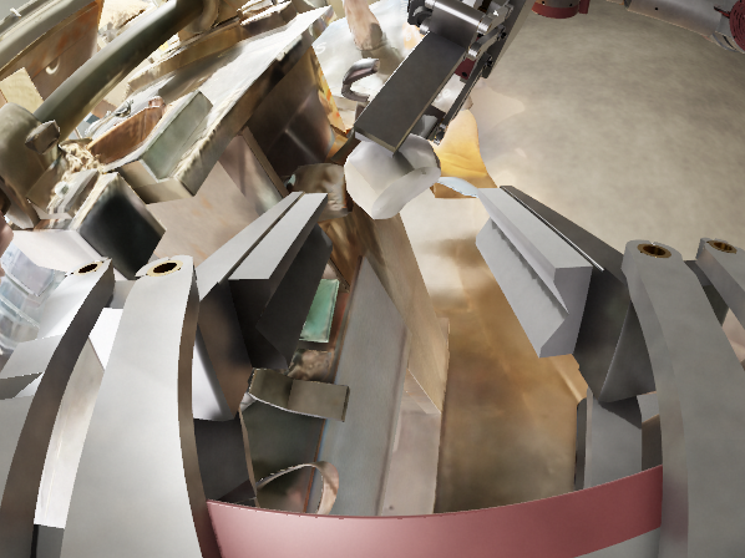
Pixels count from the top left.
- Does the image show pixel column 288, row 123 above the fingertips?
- Yes.
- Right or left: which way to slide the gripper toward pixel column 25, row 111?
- Left.
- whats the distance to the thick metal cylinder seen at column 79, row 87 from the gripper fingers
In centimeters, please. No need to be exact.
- About 35 cm.
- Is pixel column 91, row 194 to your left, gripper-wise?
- Yes.
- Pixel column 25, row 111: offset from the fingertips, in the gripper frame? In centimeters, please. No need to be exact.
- Left: 30 cm, up: 7 cm, forward: 9 cm.
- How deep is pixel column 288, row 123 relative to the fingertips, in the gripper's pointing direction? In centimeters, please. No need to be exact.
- About 31 cm.
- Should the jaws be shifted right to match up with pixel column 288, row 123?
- No.
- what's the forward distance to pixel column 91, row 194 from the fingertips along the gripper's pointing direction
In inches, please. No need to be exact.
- About 3 in.
